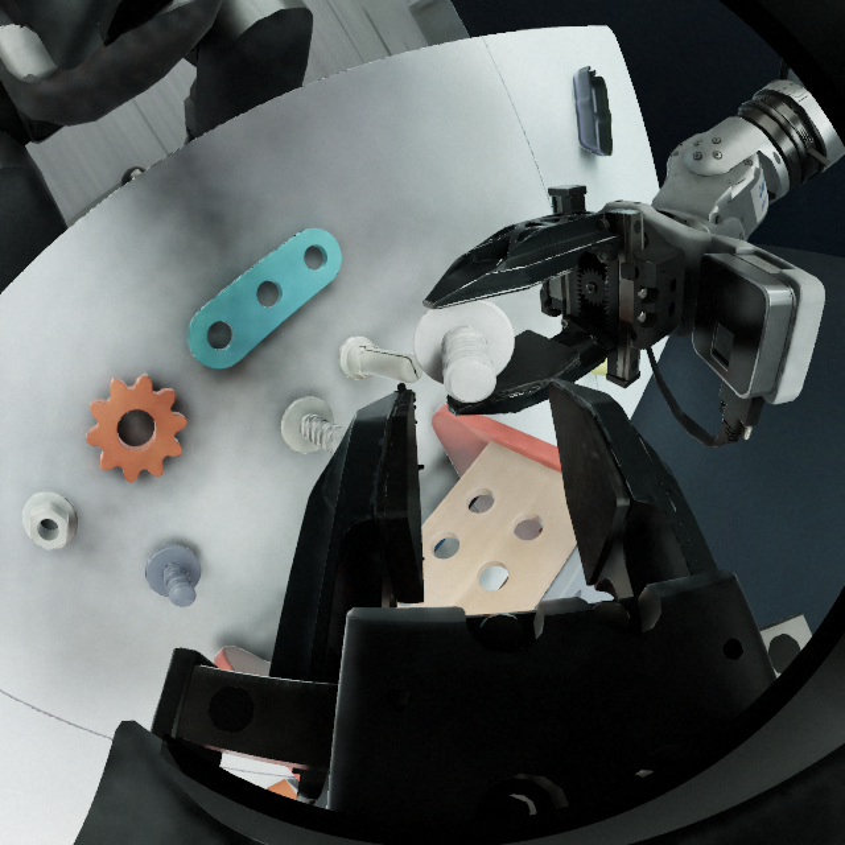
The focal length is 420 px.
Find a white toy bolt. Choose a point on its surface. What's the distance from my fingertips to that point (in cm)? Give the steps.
Where the fingertips would meet: pixel (478, 390), depth ≈ 10.8 cm
White toy bolt: pixel (473, 347), depth ≈ 11.9 cm
Ahead = object depth - fingertip depth = 11.9 - 10.8 = 1.1 cm
Right of the fingertips ≈ 0.0 cm
Down from the fingertips ≈ -1.3 cm
Straight-line distance = √(ahead² + right² + down²) = √(1.1² + 0.0² + (-1.3)²) = 1.7 cm
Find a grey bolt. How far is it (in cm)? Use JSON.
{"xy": [181, 571], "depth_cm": 18.9}
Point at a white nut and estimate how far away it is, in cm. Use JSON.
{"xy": [32, 510], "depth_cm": 13.9}
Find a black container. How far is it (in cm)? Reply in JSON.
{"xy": [598, 97], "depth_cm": 36.9}
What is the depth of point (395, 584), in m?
0.072
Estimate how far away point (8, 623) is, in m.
0.132
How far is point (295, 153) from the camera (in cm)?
19.7
